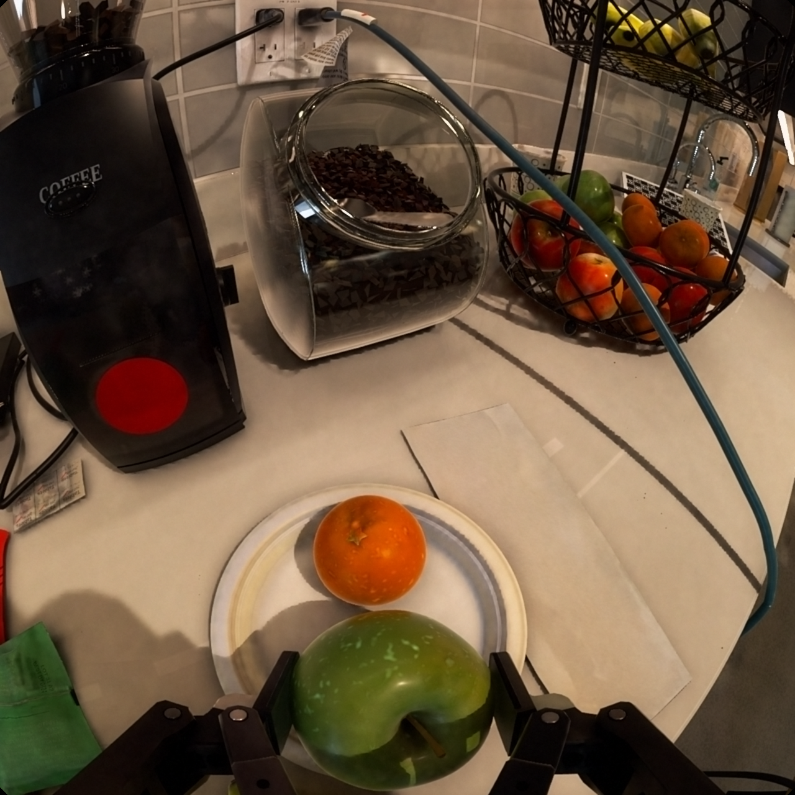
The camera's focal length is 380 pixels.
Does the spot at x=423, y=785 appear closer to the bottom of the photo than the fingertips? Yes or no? Yes.
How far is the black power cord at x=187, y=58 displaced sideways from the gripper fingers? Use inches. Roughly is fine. Around 7 in to the left.
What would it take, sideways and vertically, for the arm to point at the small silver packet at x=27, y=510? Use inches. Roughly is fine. 10 in to the left and 1 in up should do it.
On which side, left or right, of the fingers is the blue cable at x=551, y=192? Confirmed: right.
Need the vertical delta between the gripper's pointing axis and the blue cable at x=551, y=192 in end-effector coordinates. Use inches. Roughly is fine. It's 10 in up.
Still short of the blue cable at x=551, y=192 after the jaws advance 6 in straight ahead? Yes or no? no
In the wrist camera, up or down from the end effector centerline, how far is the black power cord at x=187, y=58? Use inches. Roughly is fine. Estimate: 15 in up.
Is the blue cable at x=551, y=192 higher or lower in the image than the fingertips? The blue cable at x=551, y=192 is higher in the image.
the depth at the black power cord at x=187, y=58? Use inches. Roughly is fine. I'd say 7 in.
